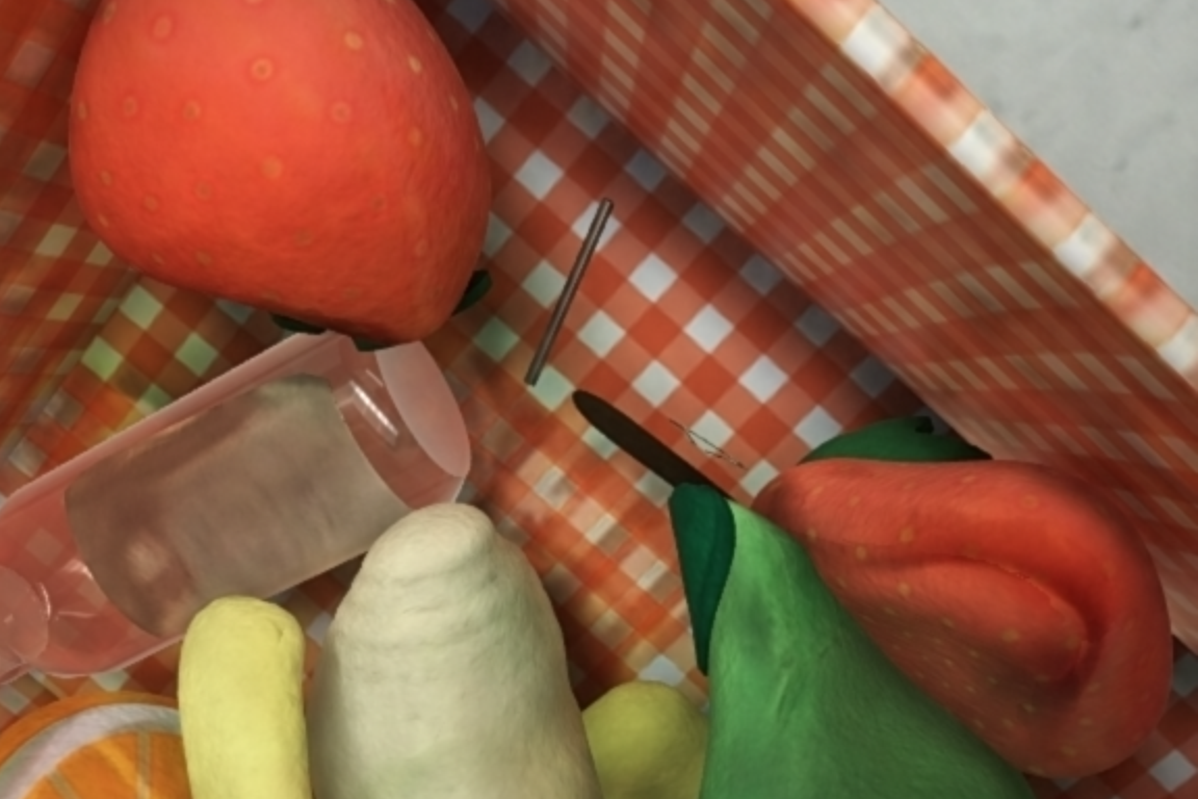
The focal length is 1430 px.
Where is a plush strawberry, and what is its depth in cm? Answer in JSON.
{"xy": [360, 163], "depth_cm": 15.1}
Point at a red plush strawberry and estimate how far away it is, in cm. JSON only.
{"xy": [1086, 616], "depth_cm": 15.0}
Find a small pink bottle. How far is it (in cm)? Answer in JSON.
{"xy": [317, 494], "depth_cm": 18.9}
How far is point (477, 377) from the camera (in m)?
0.212
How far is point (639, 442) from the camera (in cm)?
18.1
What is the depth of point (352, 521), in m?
0.193
